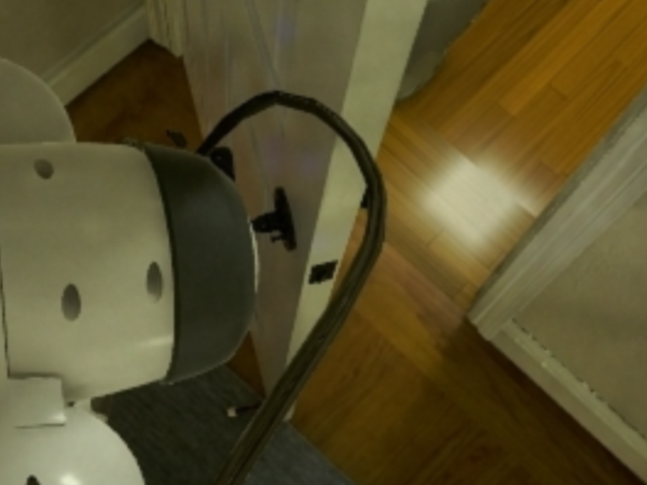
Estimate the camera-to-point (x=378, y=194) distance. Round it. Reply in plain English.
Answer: 0.5 m, roughly.
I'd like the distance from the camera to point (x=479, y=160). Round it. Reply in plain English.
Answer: It's roughly 2.0 m from the lens.
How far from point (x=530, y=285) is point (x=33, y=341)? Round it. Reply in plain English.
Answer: Best guess: 1.3 m.
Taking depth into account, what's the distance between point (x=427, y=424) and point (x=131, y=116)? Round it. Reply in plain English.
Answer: About 0.9 m apart.
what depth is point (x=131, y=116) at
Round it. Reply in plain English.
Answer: The depth is 1.9 m.
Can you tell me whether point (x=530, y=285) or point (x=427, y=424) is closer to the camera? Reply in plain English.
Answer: That's point (x=530, y=285).
